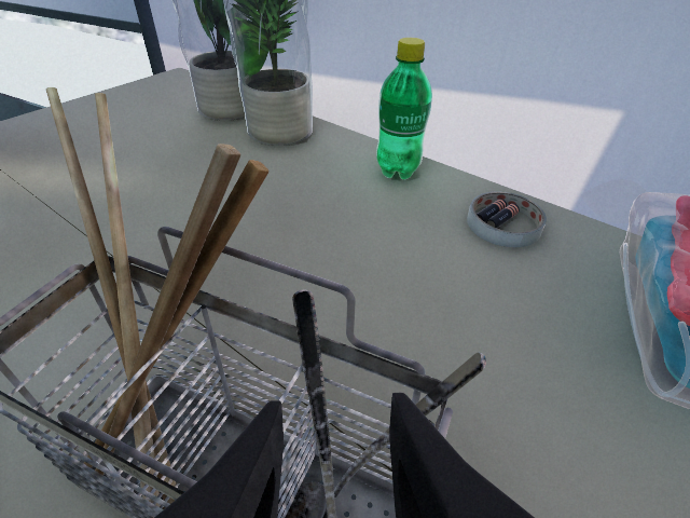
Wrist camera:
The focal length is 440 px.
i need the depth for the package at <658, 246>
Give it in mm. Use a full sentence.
The package at <658, 246> has a depth from the camera of 346 millimetres.
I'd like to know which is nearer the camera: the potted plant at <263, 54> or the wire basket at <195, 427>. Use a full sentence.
When the potted plant at <263, 54> and the wire basket at <195, 427> are compared by distance to the camera, the closer is the wire basket.
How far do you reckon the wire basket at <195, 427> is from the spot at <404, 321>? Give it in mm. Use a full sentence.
distance from the wire basket at <195, 427> to the spot at <404, 321> is roughly 197 millimetres
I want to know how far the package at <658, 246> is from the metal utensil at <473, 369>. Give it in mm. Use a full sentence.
The vector from the package at <658, 246> to the metal utensil at <473, 369> has a length of 270 millimetres.
